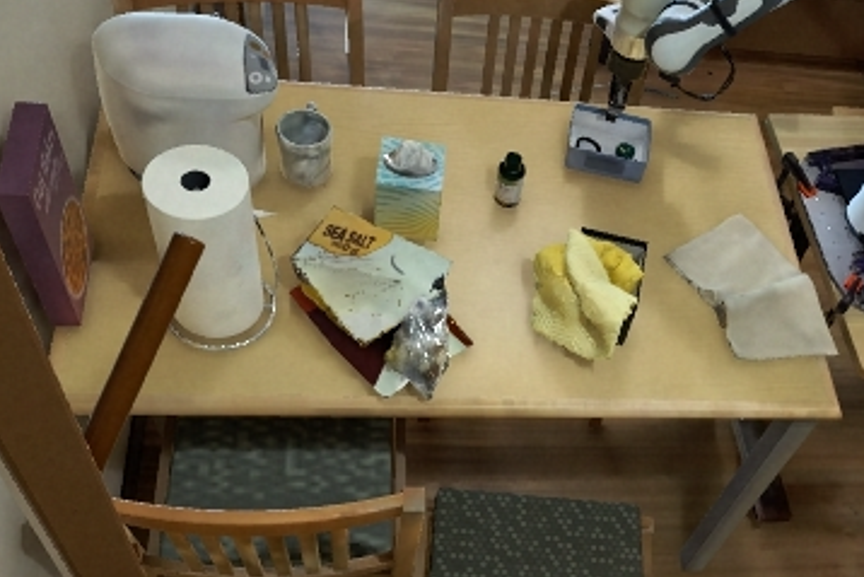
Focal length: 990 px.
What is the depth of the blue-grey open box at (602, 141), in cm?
198.0
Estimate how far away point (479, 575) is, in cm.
179.9
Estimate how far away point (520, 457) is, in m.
2.462
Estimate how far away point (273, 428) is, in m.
1.885
